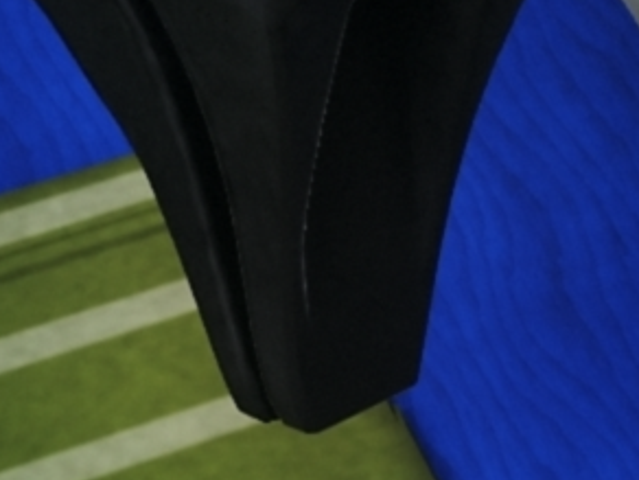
Seen from the camera, the point at x=366, y=272 lies at a depth of 0.37 m.
Relative to the camera, the point at x=233, y=456 sits at a depth of 0.47 m.
Relative to the camera, the point at x=79, y=362 sits at a depth of 0.48 m.
The distance between the lens and the point at x=576, y=470 is 0.47 m.
Along the camera's viewing axis, the point at x=106, y=386 is 0.48 m out.
Between the point at x=198, y=467 and the point at x=379, y=362, the one that lies farther from the camera is the point at x=198, y=467.
